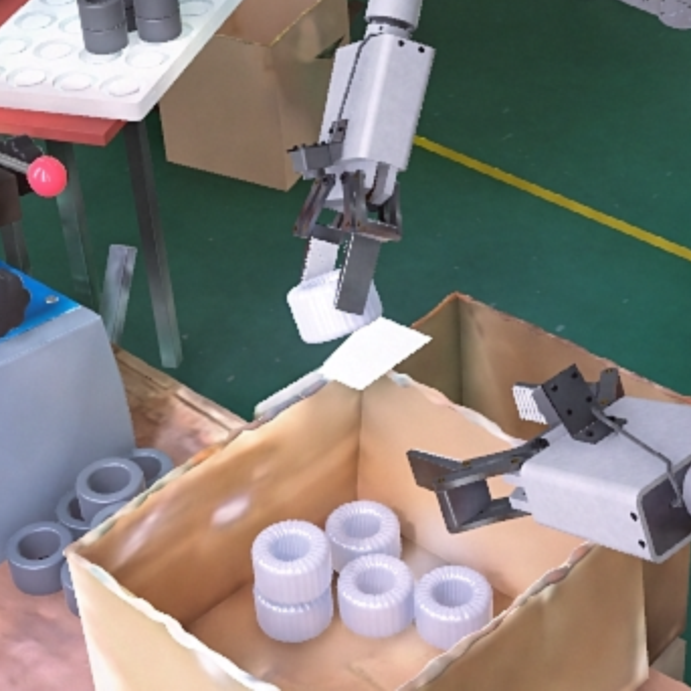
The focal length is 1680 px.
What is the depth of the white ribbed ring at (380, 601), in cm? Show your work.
Actual size ≈ 7.1 cm
Opposite edges: (375, 553), (375, 637)
Size in pixels = 637 − 553 = 84 px
Distance from the camera = focal length × actual size / size in pixels = 1680 × 7.1 / 84 = 142.0 cm
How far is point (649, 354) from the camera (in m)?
2.88
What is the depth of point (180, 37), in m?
2.28
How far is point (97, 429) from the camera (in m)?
1.56
